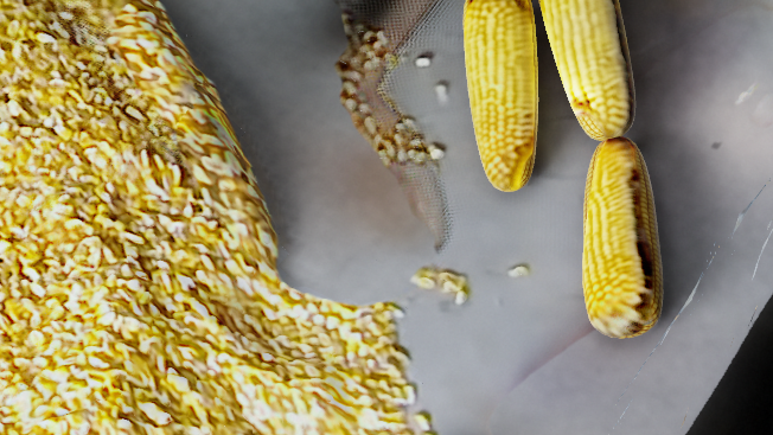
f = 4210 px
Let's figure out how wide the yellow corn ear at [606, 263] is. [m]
0.05 metres, roughly.
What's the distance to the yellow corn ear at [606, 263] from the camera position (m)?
Around 2.98 metres.
